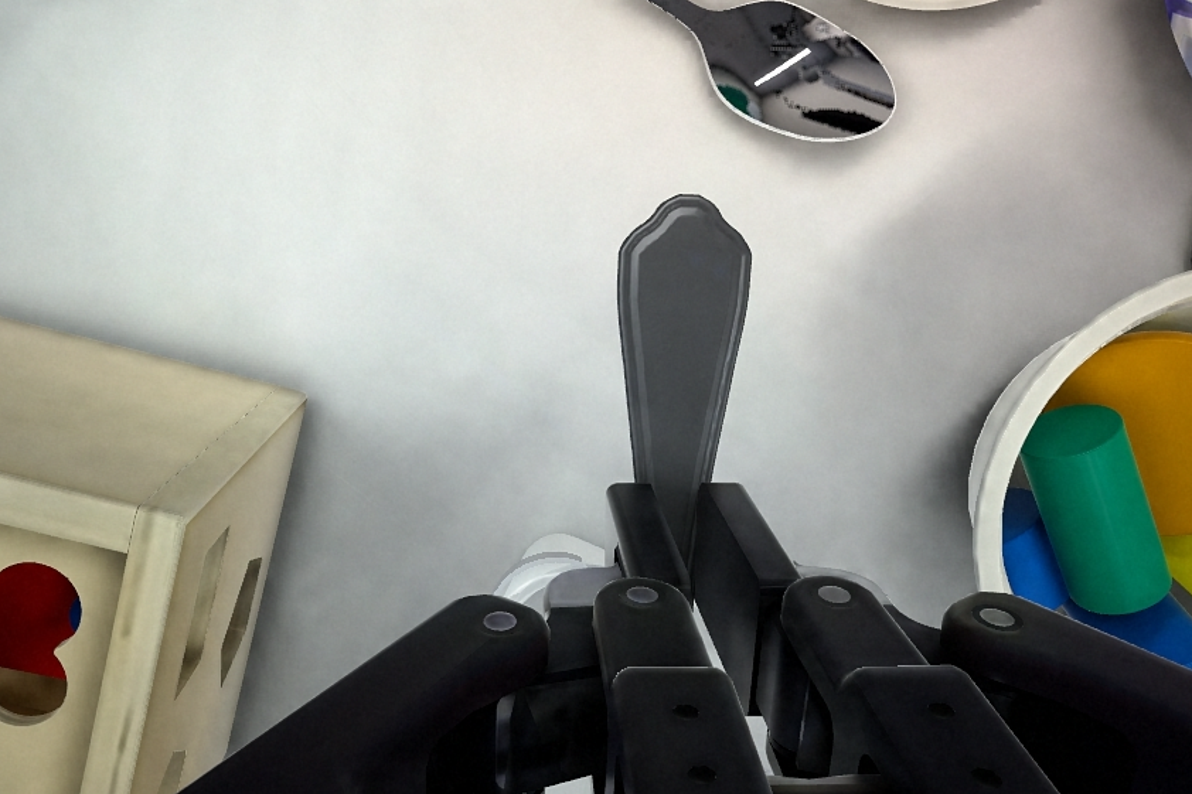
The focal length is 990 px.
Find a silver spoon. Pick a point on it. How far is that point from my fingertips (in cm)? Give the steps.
Where the fingertips would meet: at (669, 531), depth ~ 17.1 cm
Silver spoon: at (806, 61), depth ~ 31.9 cm
Ahead = object depth - fingertip depth = 31.9 - 17.1 = 14.8 cm
Right of the fingertips ~ 6.7 cm
Down from the fingertips ~ -13.3 cm
Total distance = sqrt(ahead**2 + right**2 + down**2) = sqrt(14.8**2 + 6.7**2 + (-13.3)**2) = 21.0 cm
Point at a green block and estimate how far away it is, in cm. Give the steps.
Location: (1076, 469)
Edge pixels: (1062, 407), (1126, 614)
Apparent size = sqrt((1126 - 1062)**2 + (614 - 407)**2) = 217 px
Physical size ~ 6.6 cm
Depth = focal length * physical size / apparent size = 990 * 6.6 / 217 = 30.1 cm
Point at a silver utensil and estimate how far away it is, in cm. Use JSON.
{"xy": [697, 248], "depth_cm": 16.4}
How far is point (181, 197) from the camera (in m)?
0.33
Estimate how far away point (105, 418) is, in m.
0.25
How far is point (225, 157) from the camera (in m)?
0.33
